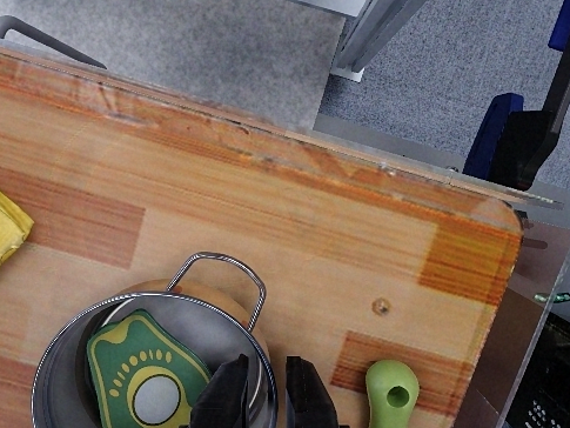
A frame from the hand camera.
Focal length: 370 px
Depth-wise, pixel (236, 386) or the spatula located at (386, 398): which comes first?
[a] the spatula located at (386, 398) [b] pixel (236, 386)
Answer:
b
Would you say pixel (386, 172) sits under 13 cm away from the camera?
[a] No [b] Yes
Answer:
a
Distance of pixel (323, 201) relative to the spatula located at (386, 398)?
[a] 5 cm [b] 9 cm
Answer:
b
